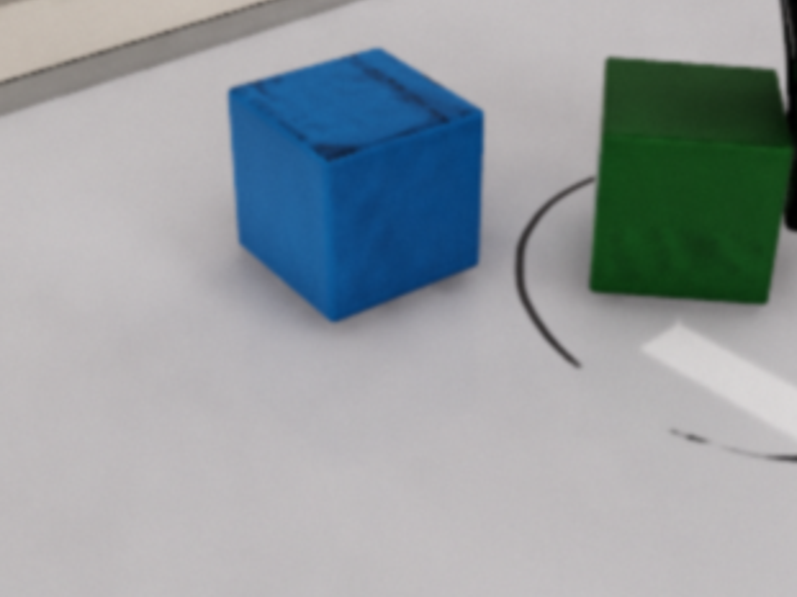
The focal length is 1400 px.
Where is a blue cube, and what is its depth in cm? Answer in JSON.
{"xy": [307, 155], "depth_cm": 33.6}
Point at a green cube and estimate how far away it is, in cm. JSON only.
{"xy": [680, 227], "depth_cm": 36.2}
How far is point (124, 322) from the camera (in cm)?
35.3
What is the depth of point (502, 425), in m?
0.328
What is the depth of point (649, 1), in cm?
55.5
